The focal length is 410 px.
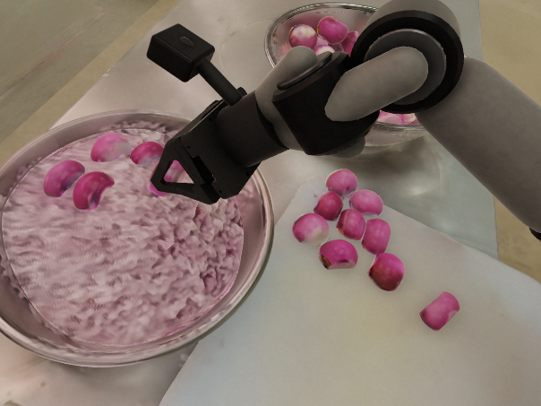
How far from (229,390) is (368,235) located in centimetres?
25.5

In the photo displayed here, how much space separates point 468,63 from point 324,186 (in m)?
0.365

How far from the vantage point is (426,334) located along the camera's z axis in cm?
50.6

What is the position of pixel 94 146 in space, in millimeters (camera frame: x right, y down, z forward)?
(-206, -65, 452)

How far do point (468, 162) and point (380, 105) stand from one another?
7.7cm

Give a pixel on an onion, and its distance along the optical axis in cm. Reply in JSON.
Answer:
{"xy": [382, 268], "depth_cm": 52.4}

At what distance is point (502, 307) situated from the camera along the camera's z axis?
545 mm

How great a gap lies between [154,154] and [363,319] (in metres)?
0.310

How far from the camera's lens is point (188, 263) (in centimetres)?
40.7

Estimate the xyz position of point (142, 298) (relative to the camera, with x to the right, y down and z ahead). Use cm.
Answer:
(-12.7, 9.3, 40.1)

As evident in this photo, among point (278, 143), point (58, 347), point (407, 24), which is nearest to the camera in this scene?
point (407, 24)

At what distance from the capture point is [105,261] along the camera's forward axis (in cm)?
39.9

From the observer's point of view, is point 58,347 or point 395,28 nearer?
point 395,28

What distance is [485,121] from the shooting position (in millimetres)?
252

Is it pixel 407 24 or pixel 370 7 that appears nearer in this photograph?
pixel 407 24

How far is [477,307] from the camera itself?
1.767ft

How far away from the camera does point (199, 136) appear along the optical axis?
31.4 centimetres

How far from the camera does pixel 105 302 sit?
397 mm
